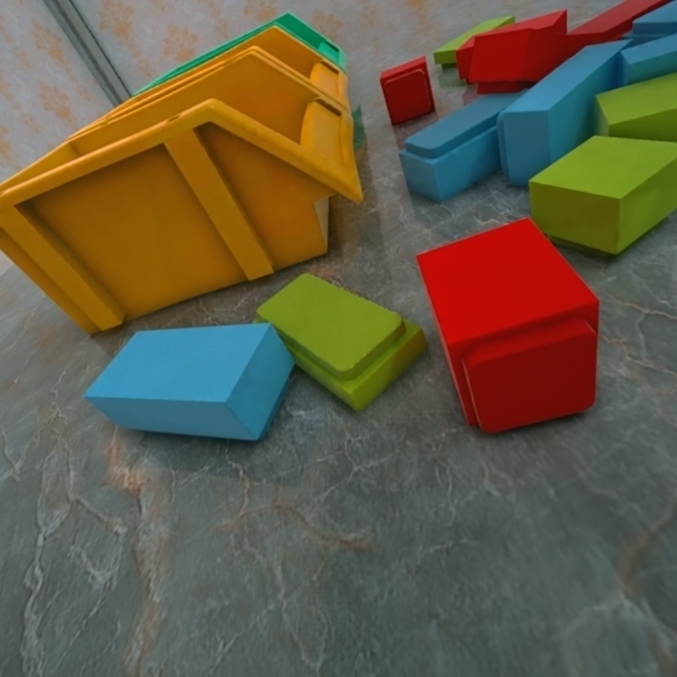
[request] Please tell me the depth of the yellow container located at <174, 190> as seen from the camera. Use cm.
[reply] 18.2 cm
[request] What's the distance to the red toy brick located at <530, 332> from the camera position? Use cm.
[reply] 9.0 cm
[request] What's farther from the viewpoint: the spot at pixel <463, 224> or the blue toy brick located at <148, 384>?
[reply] the spot at pixel <463, 224>
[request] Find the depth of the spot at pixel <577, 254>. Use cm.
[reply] 14.4 cm
